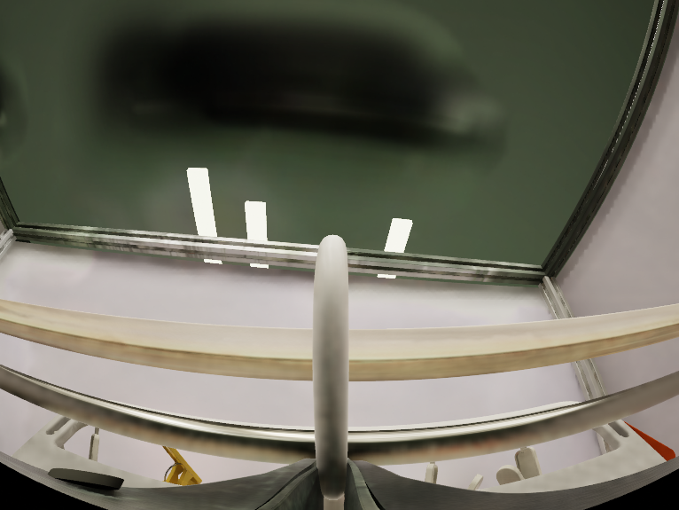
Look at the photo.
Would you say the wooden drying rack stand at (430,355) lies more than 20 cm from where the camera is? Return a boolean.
false

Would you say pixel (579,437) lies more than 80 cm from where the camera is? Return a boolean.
false

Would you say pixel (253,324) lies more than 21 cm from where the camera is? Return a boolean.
true

